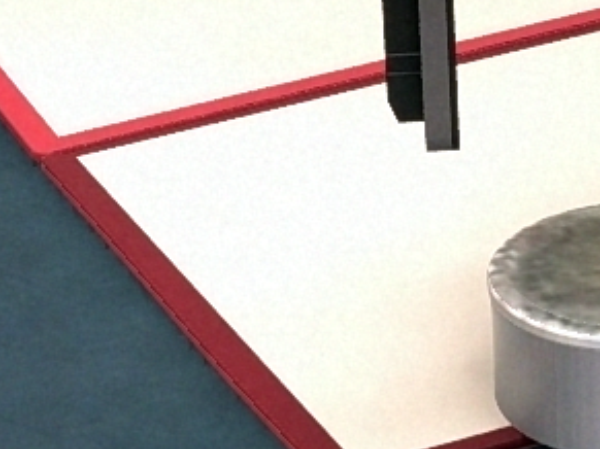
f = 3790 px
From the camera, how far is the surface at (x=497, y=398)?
~76.4 cm

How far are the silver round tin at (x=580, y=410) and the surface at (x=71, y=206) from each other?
~15.9 cm

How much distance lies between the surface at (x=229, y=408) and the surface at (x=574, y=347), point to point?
~8.0 cm

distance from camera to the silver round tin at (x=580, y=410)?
~74.2 cm

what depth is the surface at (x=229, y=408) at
~77.7 cm

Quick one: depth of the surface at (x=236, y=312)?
~80.3 cm

